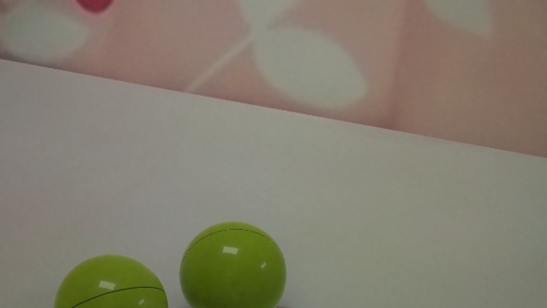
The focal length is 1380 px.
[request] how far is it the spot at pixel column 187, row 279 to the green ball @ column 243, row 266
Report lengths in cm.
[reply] 1.9 centimeters
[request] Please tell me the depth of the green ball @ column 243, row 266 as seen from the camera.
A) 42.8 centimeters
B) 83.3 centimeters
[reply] A
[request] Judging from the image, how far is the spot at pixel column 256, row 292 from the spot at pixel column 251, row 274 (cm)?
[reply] 0.6 centimeters
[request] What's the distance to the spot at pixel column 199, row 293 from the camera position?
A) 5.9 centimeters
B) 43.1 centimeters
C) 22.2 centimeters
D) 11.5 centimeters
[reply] B
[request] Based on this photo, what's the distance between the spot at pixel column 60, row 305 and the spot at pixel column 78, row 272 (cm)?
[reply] 1.1 centimeters
